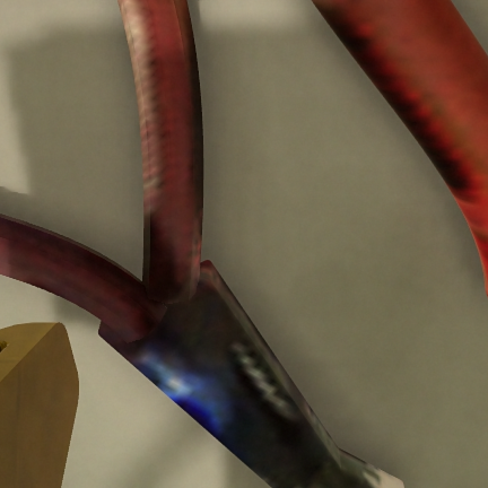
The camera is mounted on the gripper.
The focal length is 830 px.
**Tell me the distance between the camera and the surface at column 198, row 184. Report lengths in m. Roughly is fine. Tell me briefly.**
Around 0.15 metres.

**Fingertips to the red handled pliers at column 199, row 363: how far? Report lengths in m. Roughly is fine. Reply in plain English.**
About 0.06 metres from the red handled pliers at column 199, row 363.

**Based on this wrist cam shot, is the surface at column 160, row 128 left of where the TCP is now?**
Yes.

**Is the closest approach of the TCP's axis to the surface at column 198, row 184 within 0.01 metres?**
No.

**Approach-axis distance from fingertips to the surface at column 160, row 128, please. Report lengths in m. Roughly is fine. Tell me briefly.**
Close to 0.04 metres.

